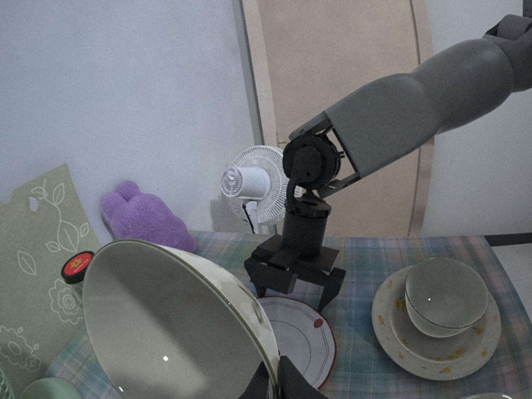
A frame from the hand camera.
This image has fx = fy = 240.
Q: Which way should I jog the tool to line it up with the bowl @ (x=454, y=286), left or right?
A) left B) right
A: B
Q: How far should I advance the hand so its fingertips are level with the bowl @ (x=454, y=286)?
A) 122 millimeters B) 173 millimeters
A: B
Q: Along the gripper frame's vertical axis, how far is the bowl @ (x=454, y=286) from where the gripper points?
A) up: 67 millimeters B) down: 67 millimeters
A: B
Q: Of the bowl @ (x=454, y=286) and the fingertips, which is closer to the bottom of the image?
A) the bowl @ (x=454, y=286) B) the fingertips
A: B
